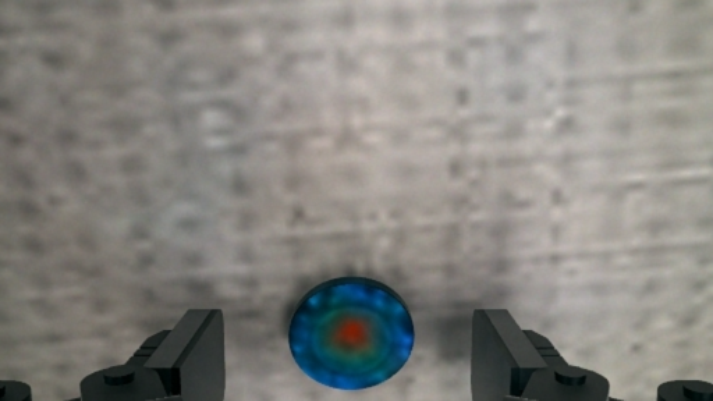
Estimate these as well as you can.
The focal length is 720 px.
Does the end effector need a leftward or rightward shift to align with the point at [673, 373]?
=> right
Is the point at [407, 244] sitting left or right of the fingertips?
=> right
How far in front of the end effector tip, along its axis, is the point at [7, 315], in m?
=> 0.007
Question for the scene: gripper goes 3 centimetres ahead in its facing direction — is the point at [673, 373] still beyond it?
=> no
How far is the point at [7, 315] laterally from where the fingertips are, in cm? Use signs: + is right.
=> -7.8
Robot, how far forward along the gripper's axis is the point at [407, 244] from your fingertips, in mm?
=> 5
